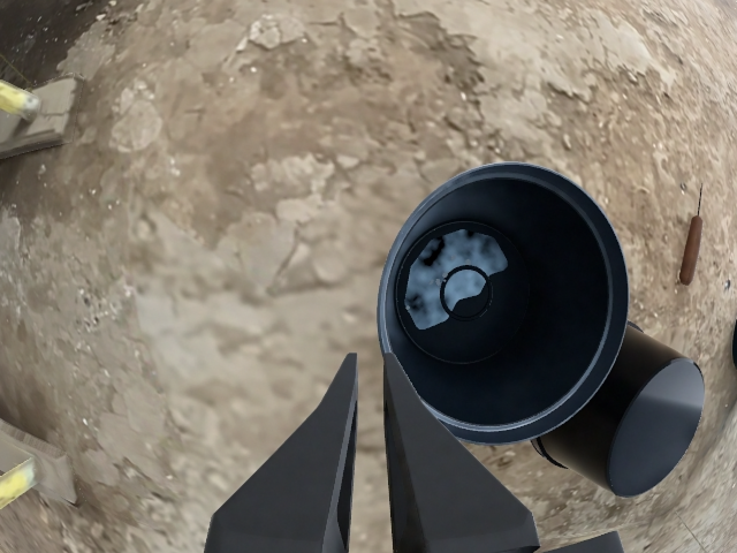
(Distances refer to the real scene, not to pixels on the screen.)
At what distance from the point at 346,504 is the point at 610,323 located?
0.179 m

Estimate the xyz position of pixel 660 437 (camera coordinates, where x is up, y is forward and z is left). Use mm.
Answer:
(-113, 171, -206)

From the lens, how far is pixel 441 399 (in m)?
0.192

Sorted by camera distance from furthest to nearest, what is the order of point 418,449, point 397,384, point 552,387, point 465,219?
point 465,219
point 552,387
point 397,384
point 418,449

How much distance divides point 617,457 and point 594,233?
14.7cm

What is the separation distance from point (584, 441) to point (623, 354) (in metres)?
0.067

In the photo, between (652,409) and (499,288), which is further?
(499,288)

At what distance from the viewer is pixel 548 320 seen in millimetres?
229

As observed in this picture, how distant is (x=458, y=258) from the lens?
249mm

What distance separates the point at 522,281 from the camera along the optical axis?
0.830 ft

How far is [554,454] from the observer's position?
234 millimetres

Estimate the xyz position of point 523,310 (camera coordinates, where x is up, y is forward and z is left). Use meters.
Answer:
(-0.026, 0.254, -0.119)

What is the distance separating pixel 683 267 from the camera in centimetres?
25.6

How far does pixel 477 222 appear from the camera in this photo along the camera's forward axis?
249 millimetres

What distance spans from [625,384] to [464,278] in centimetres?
13.8

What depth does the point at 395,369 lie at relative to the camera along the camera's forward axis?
10.2cm

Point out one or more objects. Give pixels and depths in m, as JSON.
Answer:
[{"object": "black plastic pot", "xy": [496, 320], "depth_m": 0.253}]
